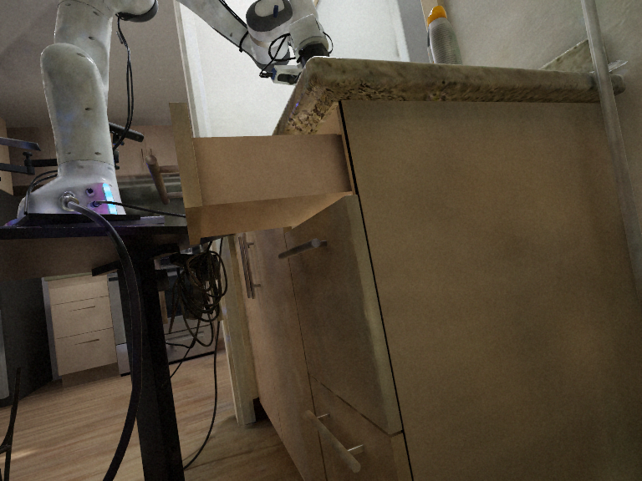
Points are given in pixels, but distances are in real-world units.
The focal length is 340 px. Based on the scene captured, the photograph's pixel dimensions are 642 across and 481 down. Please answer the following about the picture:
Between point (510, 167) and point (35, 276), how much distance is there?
1.13m

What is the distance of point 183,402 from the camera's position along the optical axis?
184.2 centimetres

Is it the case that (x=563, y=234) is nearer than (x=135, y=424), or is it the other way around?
(x=563, y=234)

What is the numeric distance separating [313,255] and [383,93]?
25.4 cm

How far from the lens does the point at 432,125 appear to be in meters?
0.47

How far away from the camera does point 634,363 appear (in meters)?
0.54

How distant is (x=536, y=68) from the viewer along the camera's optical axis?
2.324 ft

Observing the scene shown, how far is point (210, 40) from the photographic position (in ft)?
5.19

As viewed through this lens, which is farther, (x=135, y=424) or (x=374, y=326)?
(x=135, y=424)

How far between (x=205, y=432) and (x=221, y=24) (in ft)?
4.86

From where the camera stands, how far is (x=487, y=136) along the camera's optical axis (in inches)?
19.61

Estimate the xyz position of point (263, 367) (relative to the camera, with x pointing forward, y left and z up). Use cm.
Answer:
(119.1, 20.2, -44.7)

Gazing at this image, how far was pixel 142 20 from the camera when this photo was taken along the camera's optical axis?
0.93 metres

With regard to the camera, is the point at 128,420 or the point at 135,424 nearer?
the point at 128,420

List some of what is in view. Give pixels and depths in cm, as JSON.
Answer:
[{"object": "drawer", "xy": [347, 309], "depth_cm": 44.5}, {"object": "cabinet door", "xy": [289, 382], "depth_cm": 83.1}]

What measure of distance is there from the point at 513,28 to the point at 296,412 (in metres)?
1.00

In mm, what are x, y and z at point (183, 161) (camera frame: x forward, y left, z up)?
(346, 141, 81)

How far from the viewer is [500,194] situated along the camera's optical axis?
1.611 ft
